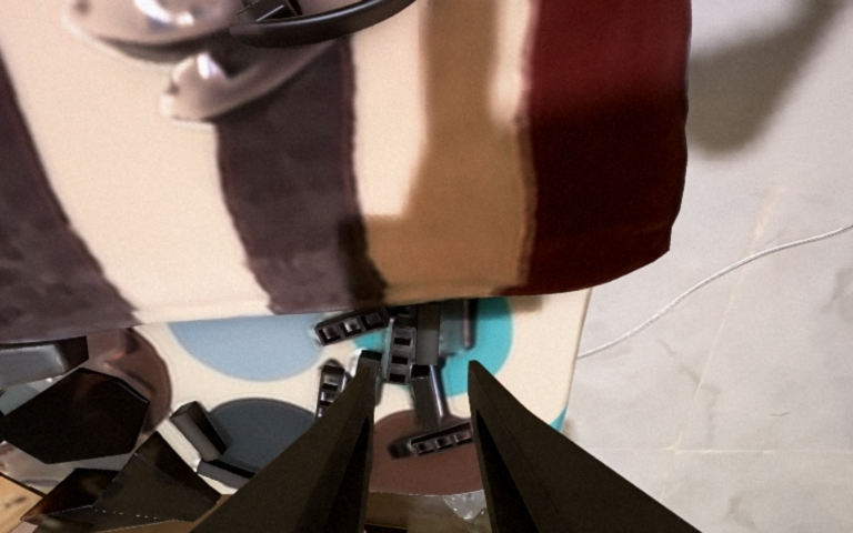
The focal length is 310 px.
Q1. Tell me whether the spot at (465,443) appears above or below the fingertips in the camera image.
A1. below

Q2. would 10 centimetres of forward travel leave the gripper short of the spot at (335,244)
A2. no

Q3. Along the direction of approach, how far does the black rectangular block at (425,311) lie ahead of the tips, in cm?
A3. 7.0

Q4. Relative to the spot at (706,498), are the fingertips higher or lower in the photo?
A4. higher

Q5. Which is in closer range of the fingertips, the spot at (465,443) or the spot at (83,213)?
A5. spot at (465,443)

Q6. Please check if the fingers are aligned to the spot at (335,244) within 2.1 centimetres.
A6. no

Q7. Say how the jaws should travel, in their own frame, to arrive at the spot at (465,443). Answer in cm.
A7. 3.2 right, 12.2 down and 6.1 forward

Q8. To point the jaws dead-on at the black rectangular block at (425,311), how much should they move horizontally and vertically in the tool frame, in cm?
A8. 0.5 right and 2.0 down

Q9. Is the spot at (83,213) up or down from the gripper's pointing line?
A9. up

